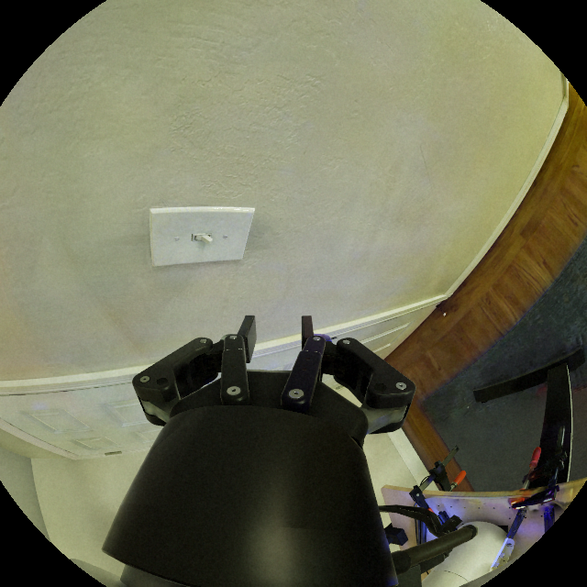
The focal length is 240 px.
Is the spot at pixel (170, 105) more distant from the camera than 300 millimeters? (Y/N) Answer: N
Is the white light switch at (232, 221) more distant from the camera than 400 millimeters? (Y/N) Answer: N
Is the spot at pixel (221, 144) more distant from the camera than 100 millimeters? (Y/N) Answer: Y
Is the spot at pixel (98, 343) more distant from the camera than 200 millimeters? (Y/N) Answer: Y
Is the spot at pixel (313, 295) more distant from the camera than 290 millimeters? (Y/N) Answer: Y
Is the spot at pixel (121, 364) more distant from the camera than 200 millimeters? (Y/N) Answer: Y
Say whether the spot at pixel (119, 169) is located less than 70 millimeters from the camera that shot this. (Y/N) Answer: N
What's the z-distance of the spot at pixel (300, 169) from the camera, in millimeters? Answer: around 262 millimeters
